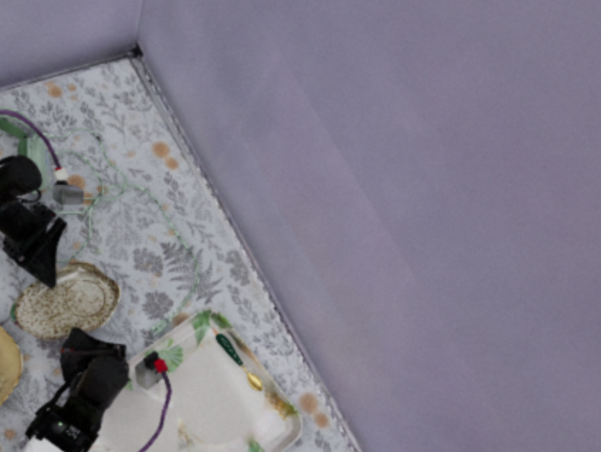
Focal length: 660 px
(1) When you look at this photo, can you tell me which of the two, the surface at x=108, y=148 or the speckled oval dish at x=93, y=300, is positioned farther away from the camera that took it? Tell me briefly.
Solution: My answer is the surface at x=108, y=148.
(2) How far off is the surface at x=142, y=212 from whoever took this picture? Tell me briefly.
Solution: About 4.3 feet from the camera.
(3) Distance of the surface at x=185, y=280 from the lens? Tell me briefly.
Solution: Looks like 4.2 feet.
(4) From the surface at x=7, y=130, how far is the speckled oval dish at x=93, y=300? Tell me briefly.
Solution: My estimate is 1.4 feet.
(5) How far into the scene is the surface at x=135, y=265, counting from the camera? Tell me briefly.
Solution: Around 4.2 feet.
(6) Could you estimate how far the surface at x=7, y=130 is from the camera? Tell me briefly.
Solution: Estimated at 4.2 feet.
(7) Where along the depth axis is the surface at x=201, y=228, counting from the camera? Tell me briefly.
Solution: The surface at x=201, y=228 sits about 4.4 feet away.
